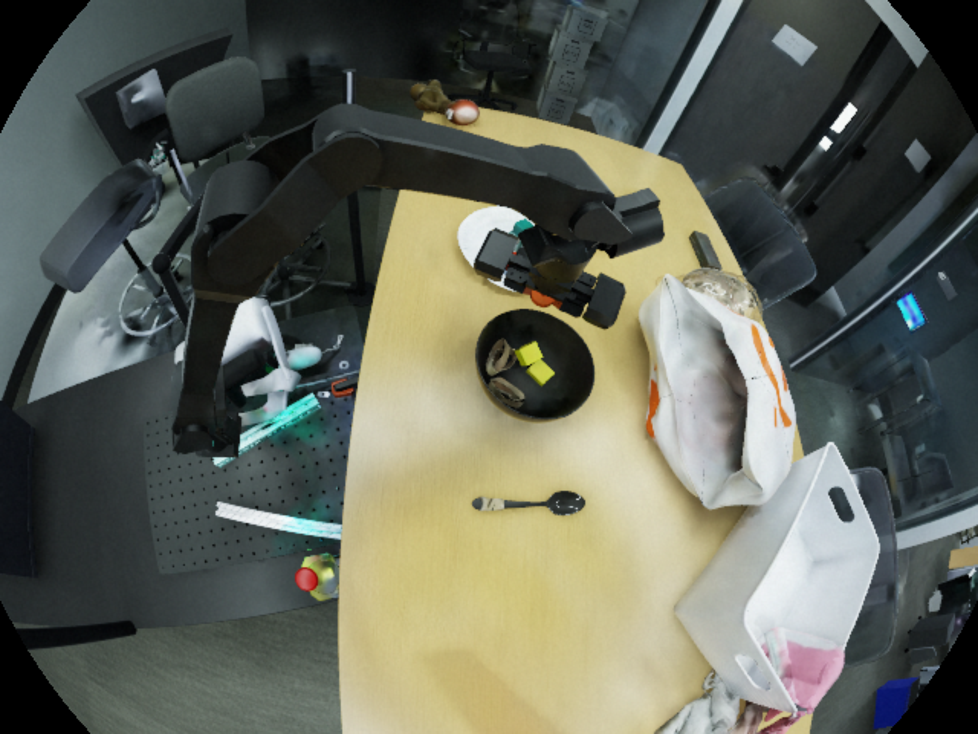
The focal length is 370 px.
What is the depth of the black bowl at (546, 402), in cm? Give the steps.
Physical span ~ 17.0 cm
Edge pixels: (475, 366), (594, 366)
Apparent span = 594 - 475 = 119 px
Distance from the camera = focal length * physical span / apparent span = 370 * 17.0 / 119 = 52.9 cm
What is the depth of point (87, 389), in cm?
49.5
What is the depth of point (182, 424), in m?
0.297
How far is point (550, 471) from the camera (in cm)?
50.3
